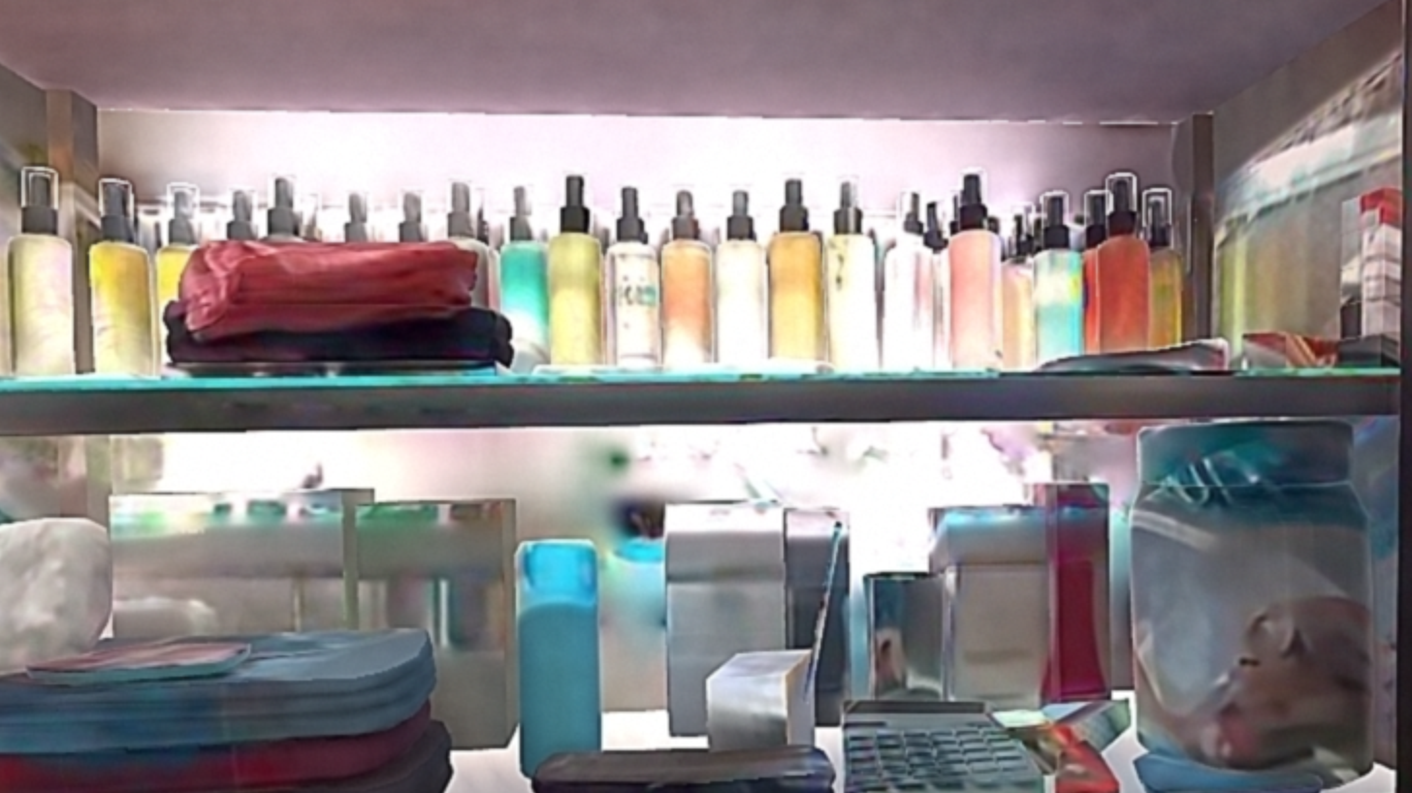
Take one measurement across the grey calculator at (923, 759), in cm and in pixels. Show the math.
Actual size ≈ 11.7 cm
Edge pixels: (841, 759), (1031, 759)
Apparent size = 1031 - 841 = 190 px
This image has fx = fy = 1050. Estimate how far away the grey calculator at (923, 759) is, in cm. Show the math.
Depth = focal length * actual size / apparent size = 1050 * 11.7 / 190 = 64.7 cm
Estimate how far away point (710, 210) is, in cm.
88.9
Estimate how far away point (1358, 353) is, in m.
0.656
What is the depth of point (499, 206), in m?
0.872
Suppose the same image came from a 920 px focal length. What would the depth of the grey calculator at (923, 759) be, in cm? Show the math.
Depth = focal length * actual size / apparent size = 920 * 11.7 / 190 = 56.7 cm
